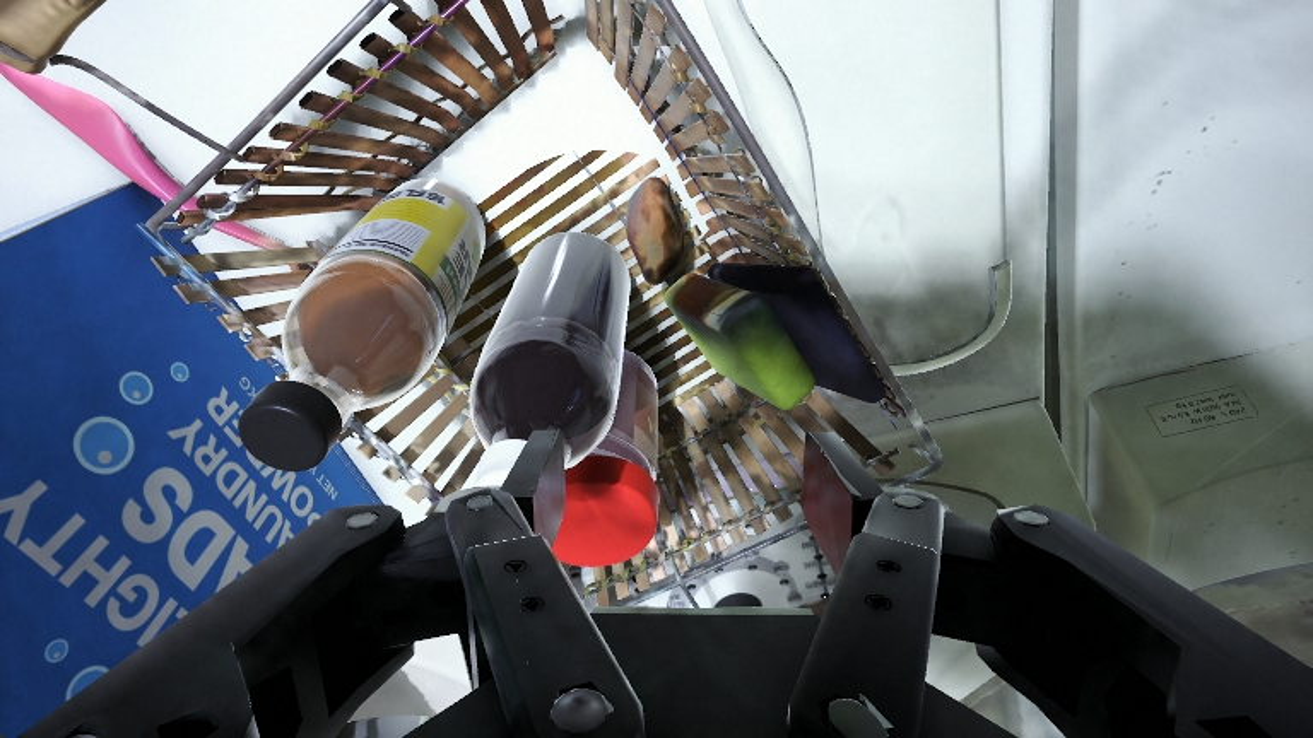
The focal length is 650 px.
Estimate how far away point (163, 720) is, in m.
0.066
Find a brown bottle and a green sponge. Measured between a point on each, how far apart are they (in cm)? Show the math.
Brown bottle: at (394, 310), depth ≈ 26.3 cm
Green sponge: at (749, 359), depth ≈ 33.2 cm
Offset in the image plane ≈ 15.4 cm
Depth offset = 33.2 − 26.3 = 6.9 cm
Distance = √(offset in the image plane² + depth offset²) = √(15.4² + 6.9²) = 16.9 cm
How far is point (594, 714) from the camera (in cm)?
6.0
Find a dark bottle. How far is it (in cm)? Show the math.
Location: (558, 363)
Edges: (480, 354), (622, 369)
Span in pixels = √((622 − 480)² + (369 − 354)²) = 143 px
Physical span ≈ 6.4 cm
Depth = focal length × physical span ÷ span in pixels = 650 × 6.4 ÷ 143 = 29.1 cm
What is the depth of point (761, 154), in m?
0.262
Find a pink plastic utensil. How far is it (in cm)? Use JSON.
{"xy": [62, 103], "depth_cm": 34.1}
